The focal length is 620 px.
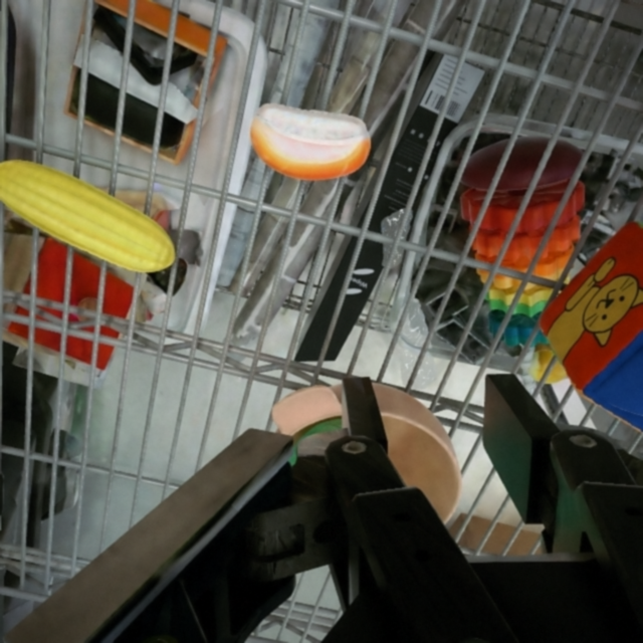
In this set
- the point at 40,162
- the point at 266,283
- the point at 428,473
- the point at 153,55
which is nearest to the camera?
the point at 40,162

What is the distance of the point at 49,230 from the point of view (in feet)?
1.066

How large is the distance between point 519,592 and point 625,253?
0.282 meters

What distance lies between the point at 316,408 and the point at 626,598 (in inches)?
10.71

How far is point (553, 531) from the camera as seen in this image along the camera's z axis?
0.417 ft

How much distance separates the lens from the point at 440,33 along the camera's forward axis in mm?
787

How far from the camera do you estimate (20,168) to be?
31.6 centimetres

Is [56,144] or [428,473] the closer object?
[428,473]

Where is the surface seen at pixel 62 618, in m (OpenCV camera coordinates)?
(-0.031, 0.036, 0.076)

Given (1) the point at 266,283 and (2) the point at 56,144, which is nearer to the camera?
(2) the point at 56,144

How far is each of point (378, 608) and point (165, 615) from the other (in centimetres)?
2.8

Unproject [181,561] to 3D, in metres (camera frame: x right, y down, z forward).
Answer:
(-0.020, 0.034, 0.088)

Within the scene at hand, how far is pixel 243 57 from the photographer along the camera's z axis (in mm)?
689

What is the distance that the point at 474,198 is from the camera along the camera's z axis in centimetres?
77.6

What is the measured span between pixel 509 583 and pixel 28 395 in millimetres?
396

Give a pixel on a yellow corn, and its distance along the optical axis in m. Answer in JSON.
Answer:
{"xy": [82, 229], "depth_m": 0.322}

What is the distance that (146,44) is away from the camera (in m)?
0.644

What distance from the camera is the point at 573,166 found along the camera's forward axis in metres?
0.692
